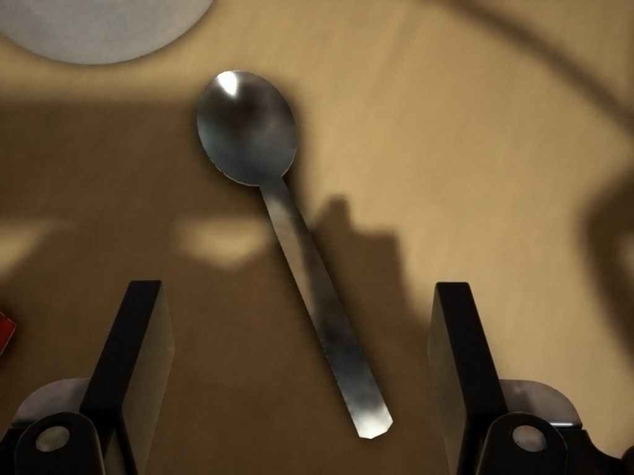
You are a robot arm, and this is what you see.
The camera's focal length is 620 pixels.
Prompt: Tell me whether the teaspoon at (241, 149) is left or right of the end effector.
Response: Left

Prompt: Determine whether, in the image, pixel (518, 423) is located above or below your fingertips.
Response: Below

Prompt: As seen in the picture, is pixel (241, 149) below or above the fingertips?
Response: Above

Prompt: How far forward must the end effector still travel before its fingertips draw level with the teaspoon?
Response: 103 mm

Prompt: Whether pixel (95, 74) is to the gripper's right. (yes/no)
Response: No

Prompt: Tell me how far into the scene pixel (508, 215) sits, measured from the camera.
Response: 234 mm

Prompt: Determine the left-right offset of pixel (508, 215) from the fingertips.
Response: Right: 76 mm

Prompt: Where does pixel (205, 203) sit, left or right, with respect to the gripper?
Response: Left

